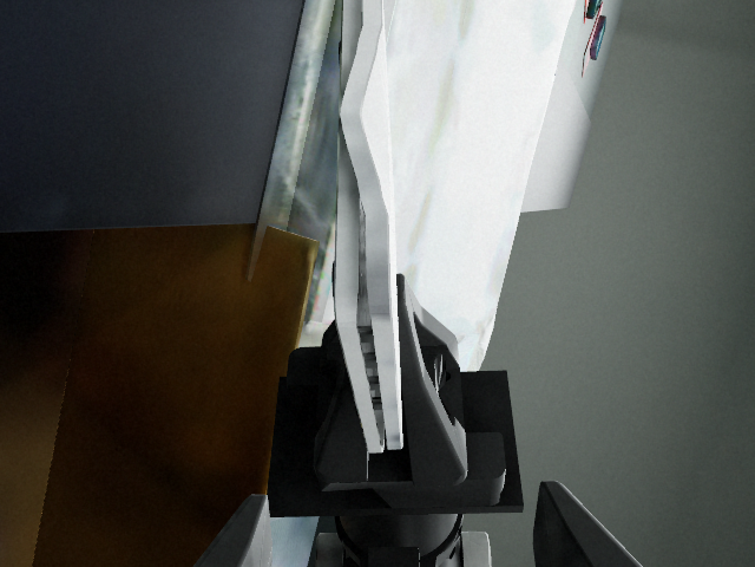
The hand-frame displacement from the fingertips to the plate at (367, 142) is 0.7 centimetres to the left, 3.4 centimetres up and 8.3 centimetres forward.
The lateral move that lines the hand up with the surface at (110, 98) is 11.6 centimetres to the left.
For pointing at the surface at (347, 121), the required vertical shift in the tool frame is up.
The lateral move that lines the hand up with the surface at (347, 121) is 1.1 centimetres to the left.
